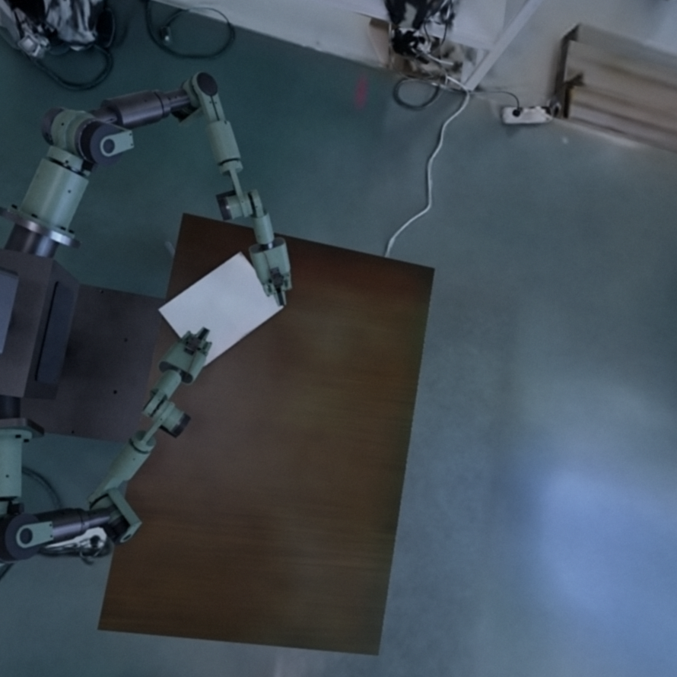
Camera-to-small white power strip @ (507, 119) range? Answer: 2.93 m
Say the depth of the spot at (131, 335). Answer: 2.17 m
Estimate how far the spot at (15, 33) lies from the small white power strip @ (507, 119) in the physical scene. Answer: 2.18 m
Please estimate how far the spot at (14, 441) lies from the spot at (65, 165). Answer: 0.56 m
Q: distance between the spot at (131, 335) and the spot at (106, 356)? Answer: 0.11 m
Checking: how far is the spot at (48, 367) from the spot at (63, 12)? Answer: 1.91 m
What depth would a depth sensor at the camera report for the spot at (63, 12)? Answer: 2.48 m
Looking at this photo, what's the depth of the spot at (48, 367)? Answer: 1.25 m
